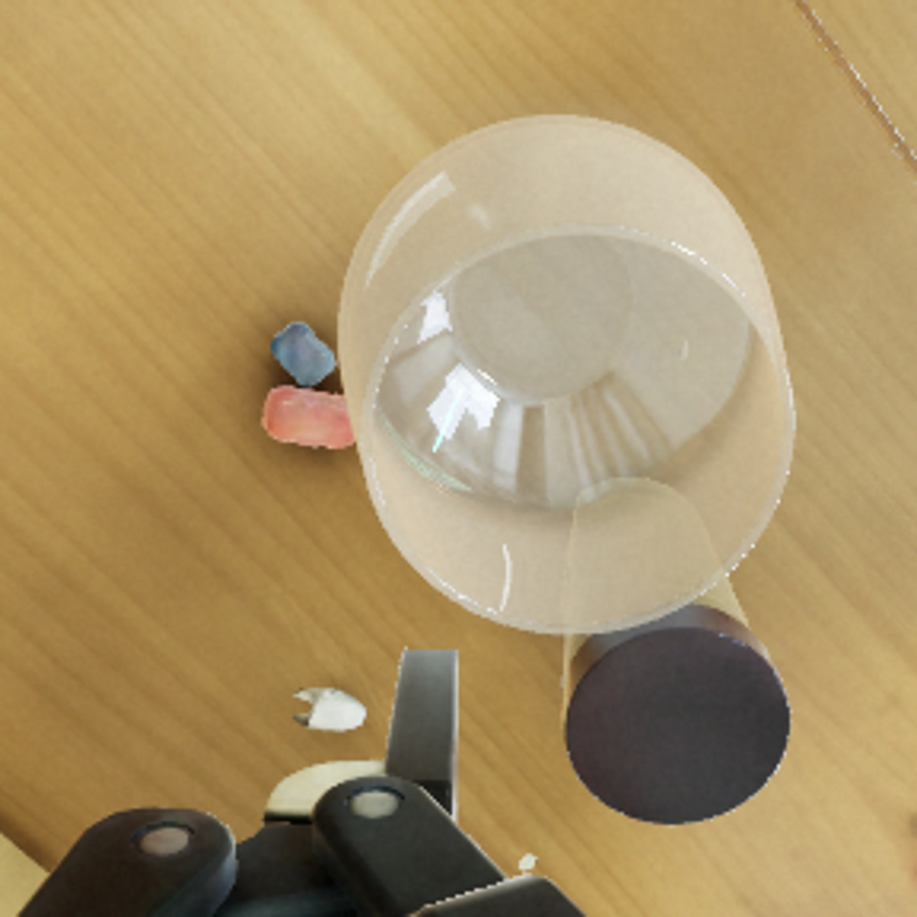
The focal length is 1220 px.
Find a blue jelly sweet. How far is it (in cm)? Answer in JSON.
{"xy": [294, 339], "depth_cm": 29.2}
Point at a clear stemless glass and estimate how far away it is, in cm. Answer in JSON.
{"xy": [603, 444], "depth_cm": 28.8}
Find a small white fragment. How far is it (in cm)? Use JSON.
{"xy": [335, 717], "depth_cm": 33.1}
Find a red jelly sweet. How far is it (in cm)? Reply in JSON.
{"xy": [313, 418], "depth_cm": 29.1}
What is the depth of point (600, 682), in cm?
23.2
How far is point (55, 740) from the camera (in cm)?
33.8
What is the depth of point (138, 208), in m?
0.289
